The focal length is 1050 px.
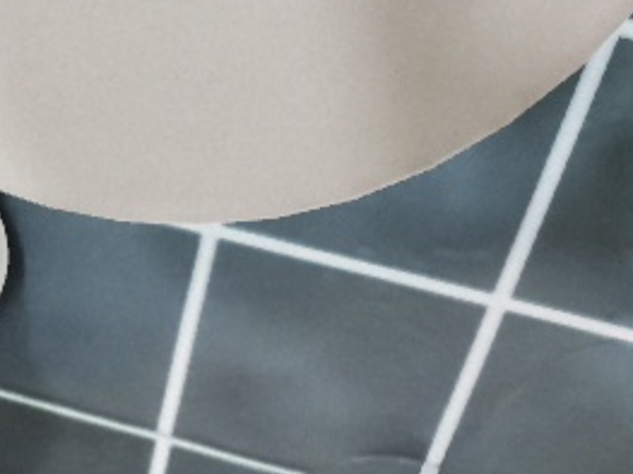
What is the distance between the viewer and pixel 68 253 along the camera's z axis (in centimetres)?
36.7

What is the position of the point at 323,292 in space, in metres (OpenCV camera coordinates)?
(0.002, 0.019, 0.367)

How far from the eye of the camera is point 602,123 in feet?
1.084

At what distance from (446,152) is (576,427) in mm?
305

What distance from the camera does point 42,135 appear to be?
0.105 meters

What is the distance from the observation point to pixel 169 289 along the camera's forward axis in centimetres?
37.1

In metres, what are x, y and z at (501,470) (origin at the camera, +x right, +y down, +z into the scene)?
(0.066, 0.085, 0.400)

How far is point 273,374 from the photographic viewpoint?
386 millimetres

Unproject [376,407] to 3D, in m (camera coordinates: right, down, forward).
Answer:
(0.021, 0.062, 0.390)

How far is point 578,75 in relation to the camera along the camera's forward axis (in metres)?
0.323

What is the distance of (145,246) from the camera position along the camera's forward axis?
363mm

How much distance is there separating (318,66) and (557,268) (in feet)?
0.887

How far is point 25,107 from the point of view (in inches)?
4.07

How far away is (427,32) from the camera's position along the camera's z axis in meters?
0.096
